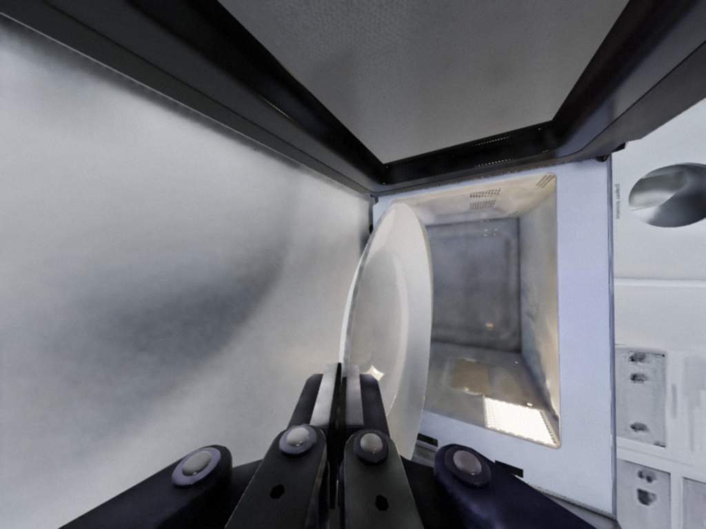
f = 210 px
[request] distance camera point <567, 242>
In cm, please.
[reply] 21.2
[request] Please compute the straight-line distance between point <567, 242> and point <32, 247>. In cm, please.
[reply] 35.6
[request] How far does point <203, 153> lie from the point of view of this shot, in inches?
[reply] 5.0
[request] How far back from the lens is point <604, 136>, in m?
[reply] 0.157
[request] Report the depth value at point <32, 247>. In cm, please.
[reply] 7.7
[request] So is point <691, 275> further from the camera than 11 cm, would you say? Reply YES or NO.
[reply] YES
